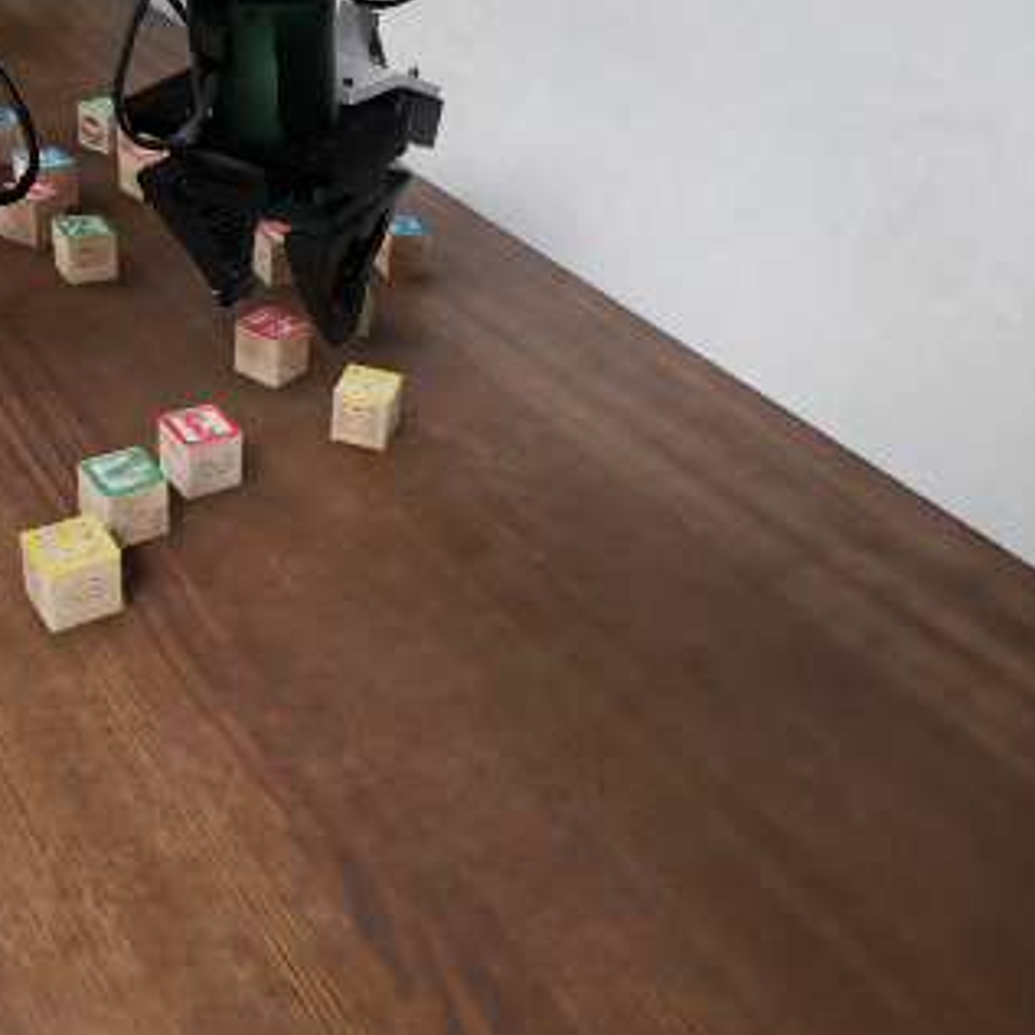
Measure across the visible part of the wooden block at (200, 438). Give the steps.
Real span ≈ 4.4 cm
Endpoints: (200, 404), (200, 495)
Span in pixels = 495 - 404 = 91 px
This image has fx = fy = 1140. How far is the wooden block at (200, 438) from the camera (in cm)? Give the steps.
Depth = focal length × real span / span in pixels = 1140 × 4.4 / 91 = 55.1 cm
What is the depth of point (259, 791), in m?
0.41
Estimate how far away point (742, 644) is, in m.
0.52
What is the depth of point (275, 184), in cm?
45.0
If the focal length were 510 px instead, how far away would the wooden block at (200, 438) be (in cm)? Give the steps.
Depth = focal length × real span / span in pixels = 510 × 4.4 / 91 = 24.7 cm
